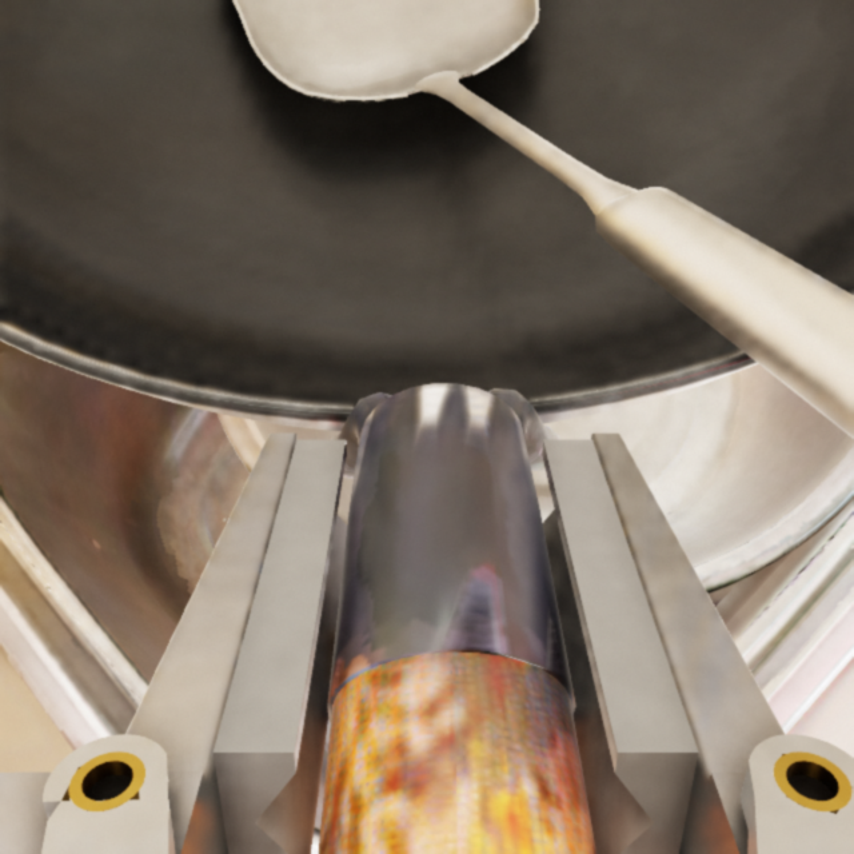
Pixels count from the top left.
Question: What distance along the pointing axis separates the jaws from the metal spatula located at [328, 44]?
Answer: about 21.3cm

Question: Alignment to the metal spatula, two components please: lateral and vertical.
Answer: left: 3.6cm, up: 4.8cm

